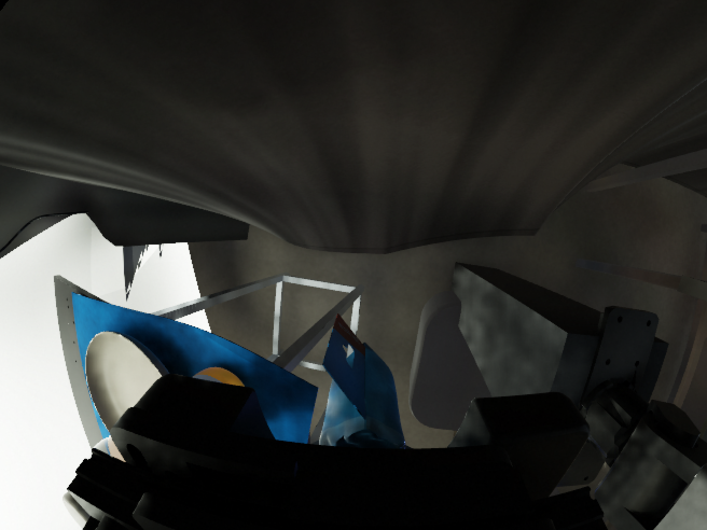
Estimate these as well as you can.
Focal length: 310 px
1. If you measured from the camera, how much farther would the spot at (509, 393) be than the spot at (548, 333)? Answer in m. Return JSON.
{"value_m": 0.063}
2. What's the distance between the blue packet at pixel (357, 391) and the spot at (626, 431)? Answer in m. Return JSON.
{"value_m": 0.227}
3. Between the spot at (613, 489) and the spot at (506, 321), how much farther out is the latter? Answer in m. Return JSON.
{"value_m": 0.273}
4. Pick the nearer of the spot at (169, 448) and the blue packet at pixel (357, 391). Return JSON.
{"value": "spot at (169, 448)"}
5. What distance is the spot at (626, 431) from the camera at? Answer in m. Return JSON.
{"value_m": 0.150}
